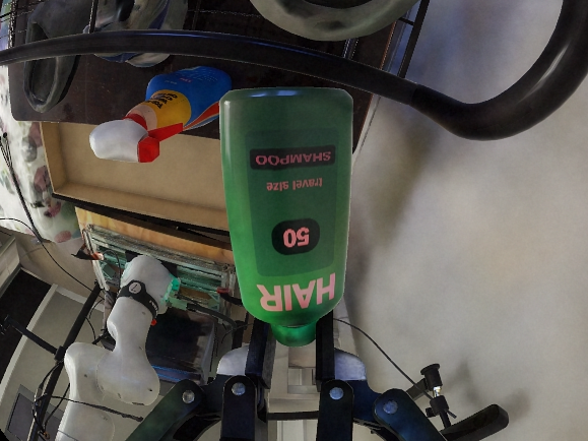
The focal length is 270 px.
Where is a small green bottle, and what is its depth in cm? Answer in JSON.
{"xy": [273, 219], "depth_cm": 7.6}
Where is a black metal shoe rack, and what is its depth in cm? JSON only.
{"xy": [572, 56], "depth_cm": 3.7}
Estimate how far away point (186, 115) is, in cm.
27.5
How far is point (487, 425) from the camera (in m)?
0.202
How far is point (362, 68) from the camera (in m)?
0.117
